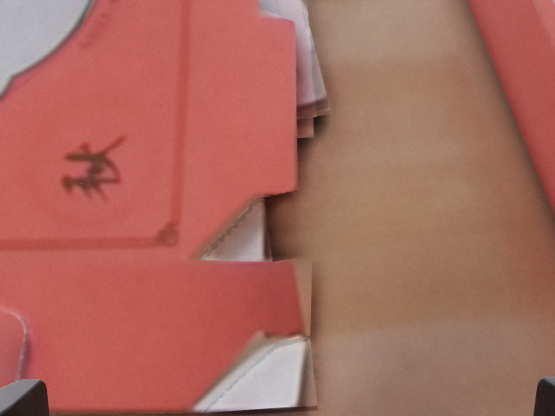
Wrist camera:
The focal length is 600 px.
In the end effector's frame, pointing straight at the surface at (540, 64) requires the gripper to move up.
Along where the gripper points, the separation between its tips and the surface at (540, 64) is 8.0 inches.
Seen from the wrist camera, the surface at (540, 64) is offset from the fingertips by 5.2 inches right.
